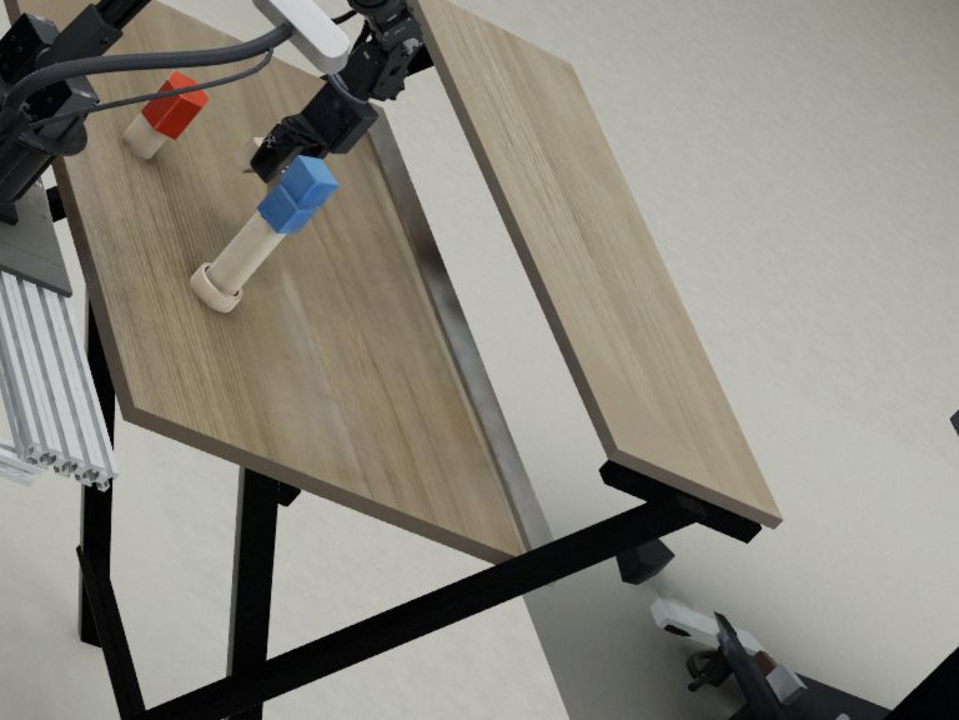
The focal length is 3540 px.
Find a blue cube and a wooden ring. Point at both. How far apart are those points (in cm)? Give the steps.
Blue cube: at (309, 180), depth ≈ 287.9 cm
Wooden ring: at (204, 286), depth ≈ 291.6 cm
Offset in the image plane ≈ 12.4 cm
Depth offset = 291.6 − 287.9 = 3.7 cm
Total distance = √(offset in the image plane² + depth offset²) = √(12.4² + 3.7²) = 12.9 cm
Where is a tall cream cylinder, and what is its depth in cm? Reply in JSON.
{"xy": [244, 259], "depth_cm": 290.8}
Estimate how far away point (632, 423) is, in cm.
296.9
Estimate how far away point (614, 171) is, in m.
3.351
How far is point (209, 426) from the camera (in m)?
2.778
